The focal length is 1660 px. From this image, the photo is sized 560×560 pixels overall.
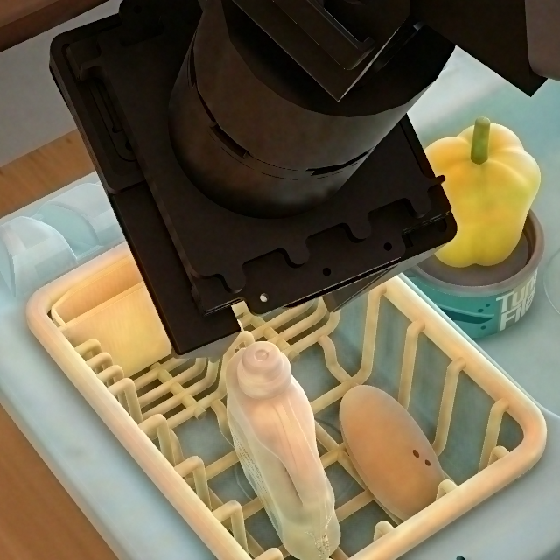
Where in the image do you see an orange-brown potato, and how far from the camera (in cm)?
(400, 475), 63.7 cm

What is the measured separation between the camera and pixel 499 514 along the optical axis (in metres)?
0.603

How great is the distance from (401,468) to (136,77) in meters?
0.225

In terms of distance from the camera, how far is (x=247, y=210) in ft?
1.535

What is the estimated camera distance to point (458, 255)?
0.711 metres

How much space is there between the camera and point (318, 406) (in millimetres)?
692

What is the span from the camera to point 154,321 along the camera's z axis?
0.683 m

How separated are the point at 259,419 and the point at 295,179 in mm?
181

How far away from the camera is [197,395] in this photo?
70.9cm

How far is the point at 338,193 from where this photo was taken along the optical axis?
480 mm

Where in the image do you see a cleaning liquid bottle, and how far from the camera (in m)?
(283, 451), 0.596 m

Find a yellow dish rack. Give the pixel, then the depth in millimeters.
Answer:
(95, 353), 655 millimeters

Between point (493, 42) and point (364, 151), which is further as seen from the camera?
point (364, 151)

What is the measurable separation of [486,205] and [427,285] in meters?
0.046

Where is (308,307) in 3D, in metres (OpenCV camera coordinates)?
(0.012, 0.012, 0.713)

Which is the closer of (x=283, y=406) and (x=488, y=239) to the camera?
(x=283, y=406)

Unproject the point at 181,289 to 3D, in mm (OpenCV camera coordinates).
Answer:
(-29, 3, 491)

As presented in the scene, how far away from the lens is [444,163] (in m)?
0.692

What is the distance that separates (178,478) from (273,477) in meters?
0.036
